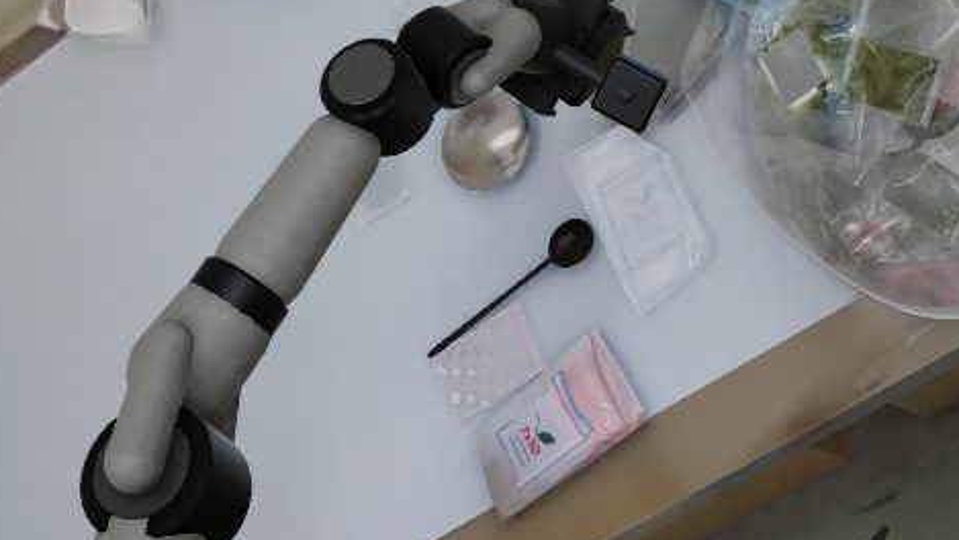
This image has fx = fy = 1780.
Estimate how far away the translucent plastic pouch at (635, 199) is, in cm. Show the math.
Actual size ≈ 14.5 cm
Opposite edges: (603, 134), (679, 286)
Apparent size = √((679 - 603)² + (286 - 134)²) = 170 px
Distance from the camera = focal length × actual size / apparent size = 1780 × 14.5 / 170 = 151.8 cm
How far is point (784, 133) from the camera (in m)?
1.25
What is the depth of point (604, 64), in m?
1.37
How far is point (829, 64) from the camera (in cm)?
122.7
